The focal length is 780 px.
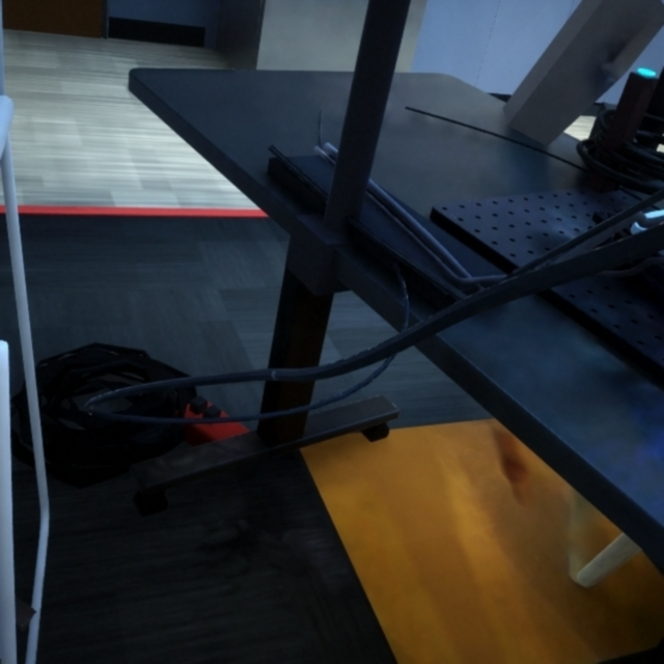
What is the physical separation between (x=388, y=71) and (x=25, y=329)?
655 mm

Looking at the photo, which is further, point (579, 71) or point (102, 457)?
point (102, 457)

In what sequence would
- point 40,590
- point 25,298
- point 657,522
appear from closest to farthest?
1. point 657,522
2. point 25,298
3. point 40,590

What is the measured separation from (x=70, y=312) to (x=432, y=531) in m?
0.99

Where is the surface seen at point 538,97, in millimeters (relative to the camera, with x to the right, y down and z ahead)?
(295, -335, 1110)

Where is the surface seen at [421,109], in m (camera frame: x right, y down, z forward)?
(0.133, -0.330, 1.154)

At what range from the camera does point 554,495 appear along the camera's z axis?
1.64 metres

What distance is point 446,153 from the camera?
1007 millimetres

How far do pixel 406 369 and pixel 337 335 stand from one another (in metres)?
0.20

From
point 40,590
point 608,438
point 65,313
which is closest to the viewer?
point 608,438

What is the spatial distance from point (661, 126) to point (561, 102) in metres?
0.14

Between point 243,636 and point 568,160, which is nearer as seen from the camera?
point 568,160

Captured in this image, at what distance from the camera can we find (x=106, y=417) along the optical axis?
401 mm

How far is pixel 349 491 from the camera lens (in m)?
1.53

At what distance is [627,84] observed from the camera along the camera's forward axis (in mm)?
894

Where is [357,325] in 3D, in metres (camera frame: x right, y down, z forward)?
(0.067, -0.018, 2.055)

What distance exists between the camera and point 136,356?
165.2 cm

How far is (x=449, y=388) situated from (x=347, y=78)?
901mm

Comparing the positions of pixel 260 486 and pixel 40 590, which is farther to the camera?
pixel 260 486

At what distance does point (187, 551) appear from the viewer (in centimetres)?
133.7

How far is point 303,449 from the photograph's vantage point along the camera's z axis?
160.8 cm

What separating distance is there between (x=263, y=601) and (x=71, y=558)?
1.060ft

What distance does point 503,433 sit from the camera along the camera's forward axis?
1787 mm
